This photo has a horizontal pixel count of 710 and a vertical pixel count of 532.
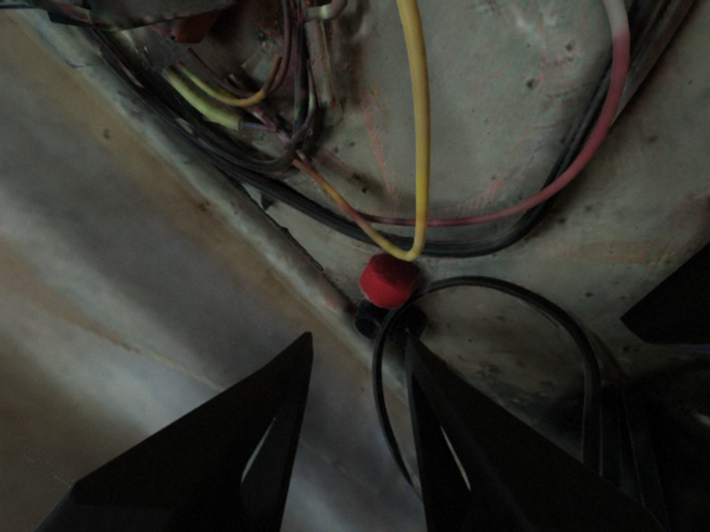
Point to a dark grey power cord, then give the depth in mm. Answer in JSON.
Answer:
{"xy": [593, 412], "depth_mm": 120}

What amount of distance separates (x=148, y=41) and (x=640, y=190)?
221mm

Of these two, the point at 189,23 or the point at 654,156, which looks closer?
the point at 654,156

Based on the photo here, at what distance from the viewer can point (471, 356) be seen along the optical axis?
157 mm

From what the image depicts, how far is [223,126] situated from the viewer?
5.55 inches

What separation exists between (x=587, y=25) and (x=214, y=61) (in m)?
0.142

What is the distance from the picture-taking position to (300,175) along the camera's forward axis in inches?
5.38

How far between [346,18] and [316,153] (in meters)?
0.050

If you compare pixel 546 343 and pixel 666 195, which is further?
pixel 546 343

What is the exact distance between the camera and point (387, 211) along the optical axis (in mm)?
127

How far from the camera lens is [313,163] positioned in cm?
12.9

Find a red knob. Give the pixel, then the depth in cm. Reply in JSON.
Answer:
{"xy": [384, 271], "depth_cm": 12.4}

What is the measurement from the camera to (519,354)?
5.54 inches

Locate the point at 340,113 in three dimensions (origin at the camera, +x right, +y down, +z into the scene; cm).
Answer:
(-0.6, -6.5, 11.0)

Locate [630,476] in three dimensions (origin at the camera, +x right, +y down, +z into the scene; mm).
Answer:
(120, 91, 113)

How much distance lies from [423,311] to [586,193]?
0.090 meters

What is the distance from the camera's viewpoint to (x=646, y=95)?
72mm

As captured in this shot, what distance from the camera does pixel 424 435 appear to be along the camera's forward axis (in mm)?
86
